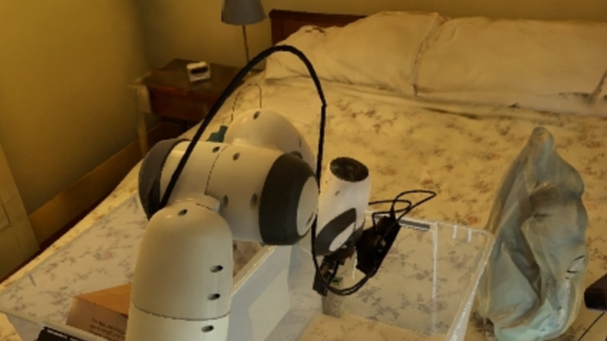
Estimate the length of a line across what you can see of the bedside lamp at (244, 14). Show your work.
Real size ≈ 18.4 cm
Endpoints: (225, 22), (264, 8)
Apparent size = sqrt((264 - 225)^2 + (22 - 8)^2) = 41 px
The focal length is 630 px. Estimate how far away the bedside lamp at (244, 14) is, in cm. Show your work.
Depth = focal length * real size / apparent size = 630 * 18.4 / 41 = 282.7 cm
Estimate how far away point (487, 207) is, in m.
1.723
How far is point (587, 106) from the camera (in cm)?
204.6
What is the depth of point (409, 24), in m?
2.374
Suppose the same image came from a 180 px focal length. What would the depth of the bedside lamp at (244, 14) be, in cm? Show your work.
Depth = focal length * real size / apparent size = 180 * 18.4 / 41 = 80.8 cm
